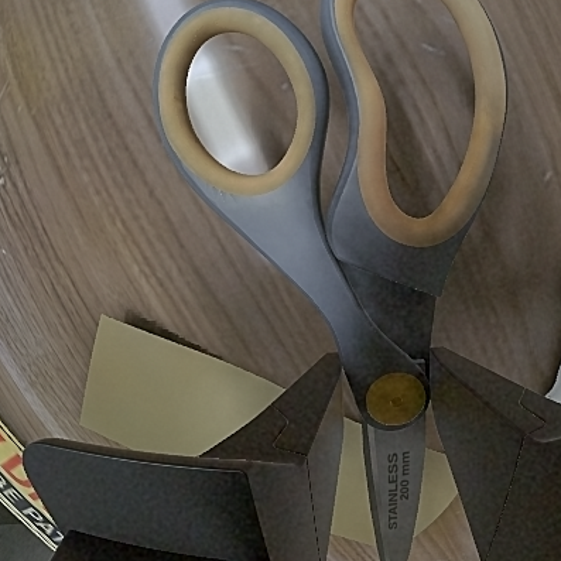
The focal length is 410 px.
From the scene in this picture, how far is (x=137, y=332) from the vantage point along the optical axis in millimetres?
159

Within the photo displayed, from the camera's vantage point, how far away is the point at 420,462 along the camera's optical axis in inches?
4.02

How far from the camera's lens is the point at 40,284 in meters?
0.170

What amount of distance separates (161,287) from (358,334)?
0.321 ft

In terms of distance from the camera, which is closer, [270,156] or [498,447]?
[498,447]

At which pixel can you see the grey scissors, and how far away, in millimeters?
(362, 290), 94 millimeters

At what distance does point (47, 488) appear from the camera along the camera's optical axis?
0.038 metres

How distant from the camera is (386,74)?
12.7 centimetres

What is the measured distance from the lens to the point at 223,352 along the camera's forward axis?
16.9 centimetres

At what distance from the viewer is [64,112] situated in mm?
144

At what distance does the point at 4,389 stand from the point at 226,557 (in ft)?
0.744

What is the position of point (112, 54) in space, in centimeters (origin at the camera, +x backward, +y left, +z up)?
(-13.4, 6.9, 8.7)

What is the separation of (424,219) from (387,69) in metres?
0.074

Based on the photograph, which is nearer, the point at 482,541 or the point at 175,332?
the point at 482,541

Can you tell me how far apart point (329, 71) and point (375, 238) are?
0.260ft

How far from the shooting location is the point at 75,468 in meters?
0.036

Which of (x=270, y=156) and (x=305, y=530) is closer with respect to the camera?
(x=305, y=530)

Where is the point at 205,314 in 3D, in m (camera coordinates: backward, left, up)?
(-0.164, 0.031, -0.014)
